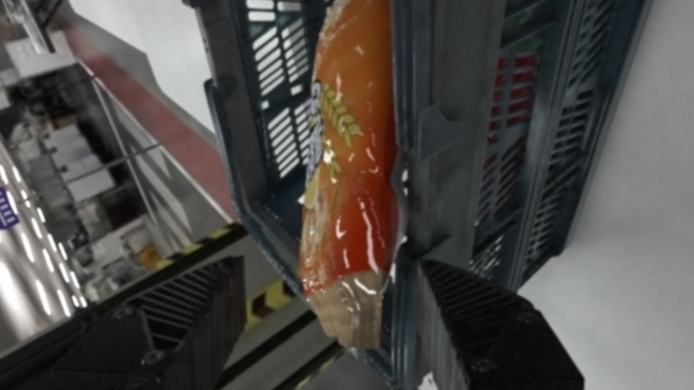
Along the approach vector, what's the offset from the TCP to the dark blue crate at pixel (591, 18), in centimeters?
Counting only the direction the gripper points, the dark blue crate at pixel (591, 18) is ahead of the jaw tips by 6.1cm.
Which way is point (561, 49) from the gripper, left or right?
In this image, point (561, 49) sits on the gripper's right.
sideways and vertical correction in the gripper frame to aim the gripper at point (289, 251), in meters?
The in-plane displacement from the gripper axis to point (289, 251) amounts to 0.038m to the left and 0.056m down.
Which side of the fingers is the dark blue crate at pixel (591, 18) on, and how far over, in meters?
The side offset from the fingertips to the dark blue crate at pixel (591, 18) works out to 0.116m to the right.
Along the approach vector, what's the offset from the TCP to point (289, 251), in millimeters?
Projected onto the approach axis, the distance from the fingertips to point (289, 251) comes to 173mm.
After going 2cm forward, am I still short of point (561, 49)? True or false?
True.
